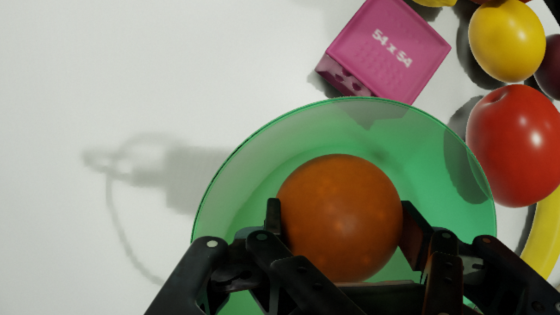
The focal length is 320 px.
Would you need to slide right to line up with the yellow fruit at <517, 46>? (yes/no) yes
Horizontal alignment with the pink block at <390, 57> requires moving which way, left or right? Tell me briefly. right
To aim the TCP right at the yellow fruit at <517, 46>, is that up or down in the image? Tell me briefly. It's up.
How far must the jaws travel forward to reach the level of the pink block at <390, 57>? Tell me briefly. Approximately 0.009 m.
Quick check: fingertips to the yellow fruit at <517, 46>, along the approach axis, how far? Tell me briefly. Close to 0.013 m.
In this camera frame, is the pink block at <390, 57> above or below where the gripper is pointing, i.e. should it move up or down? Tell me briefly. Move up in the image.
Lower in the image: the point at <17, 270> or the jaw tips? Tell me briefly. The point at <17, 270> is lower in the image.
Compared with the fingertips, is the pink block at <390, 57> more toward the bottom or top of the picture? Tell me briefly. The pink block at <390, 57> is nearer the top of the picture than the fingertips.
